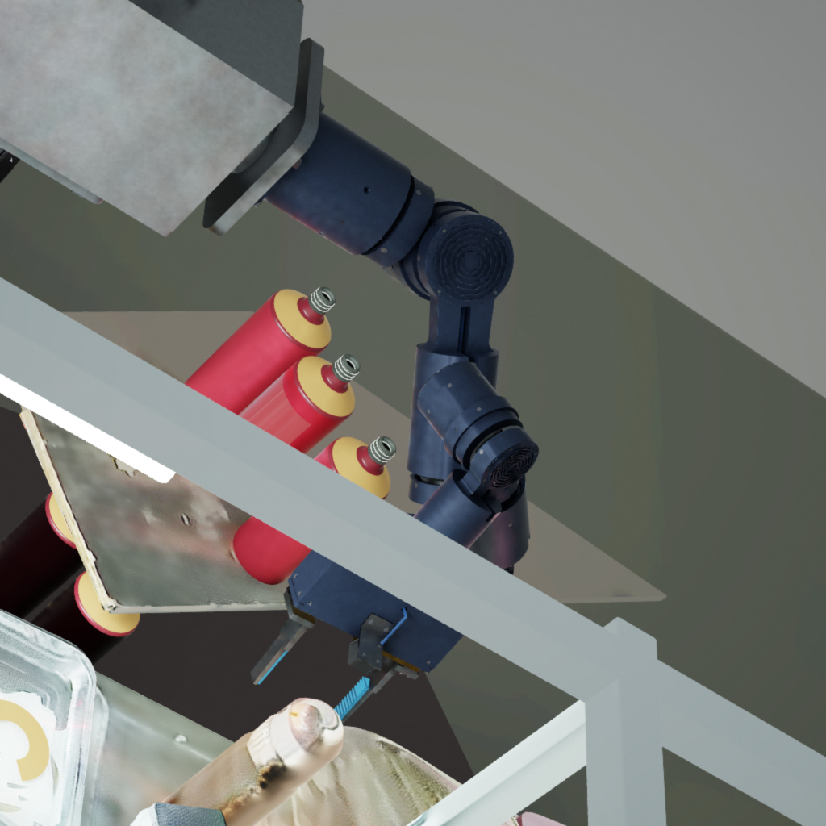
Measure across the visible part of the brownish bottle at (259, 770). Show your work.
Physical size ≈ 7.2 cm
Edge pixels: (236, 741), (284, 801)
Size in pixels = √((284 − 236)² + (801 − 741)²) = 77 px
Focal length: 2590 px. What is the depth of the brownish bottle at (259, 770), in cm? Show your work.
Distance from the camera = focal length × physical size ÷ size in pixels = 2590 × 7.2 ÷ 77 = 242.2 cm
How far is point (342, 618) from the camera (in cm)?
237.0
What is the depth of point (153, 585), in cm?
256.2
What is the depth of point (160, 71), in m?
2.336
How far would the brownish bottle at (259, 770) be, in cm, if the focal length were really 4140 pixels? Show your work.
Distance from the camera = focal length × physical size ÷ size in pixels = 4140 × 7.2 ÷ 77 = 387.1 cm
